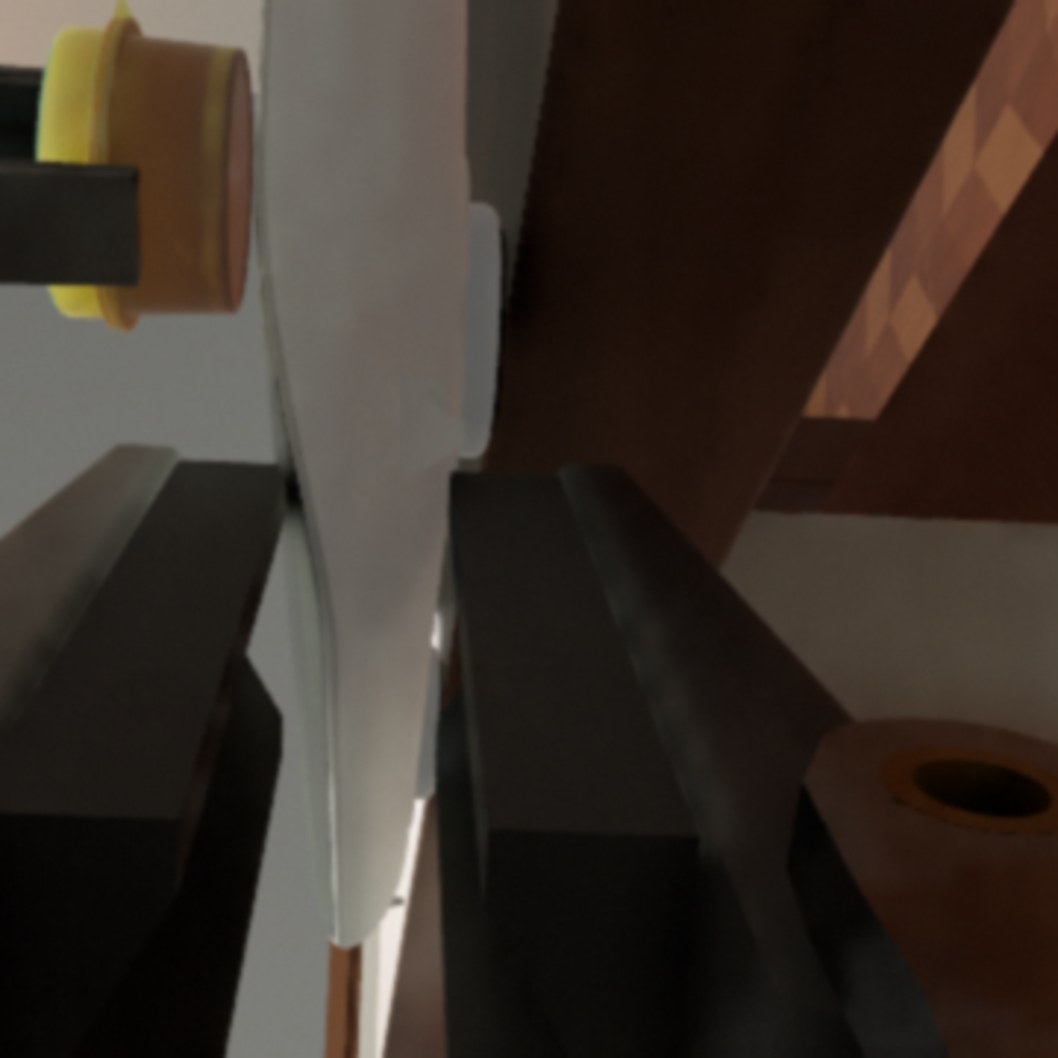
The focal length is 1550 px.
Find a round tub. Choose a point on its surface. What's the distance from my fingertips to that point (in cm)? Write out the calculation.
Where the fingertips would meet: at (363, 626), depth ≈ 10.7 cm
Round tub: at (201, 124), depth ≈ 33.0 cm
Ahead = object depth - fingertip depth = 33.0 - 10.7 = 22.3 cm
Right of the fingertips ≈ -4.5 cm
Down from the fingertips ≈ -9.3 cm
Total distance = √(ahead² + right² + down²) = √(22.3² + (-4.5)² + (-9.3)²) = 24.6 cm
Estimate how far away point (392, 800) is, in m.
0.14
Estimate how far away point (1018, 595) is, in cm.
25.2
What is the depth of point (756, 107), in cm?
10.2
